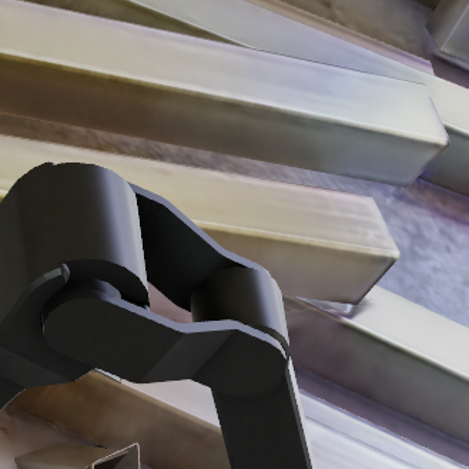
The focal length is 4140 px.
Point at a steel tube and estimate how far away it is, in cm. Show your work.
Location: (318, 120)
Edge pixels: (35, 119), (56, 7)
Size in the image = √((56 - 35)² + (119 - 7)²) = 114 px
Physical size ≈ 6.7 cm
Distance from the camera = focal length × physical size / size in the image = 4140 × 6.7 / 114 = 243.3 cm
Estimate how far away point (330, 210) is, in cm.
244.4
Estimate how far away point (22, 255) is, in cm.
172.6
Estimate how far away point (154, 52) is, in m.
2.478
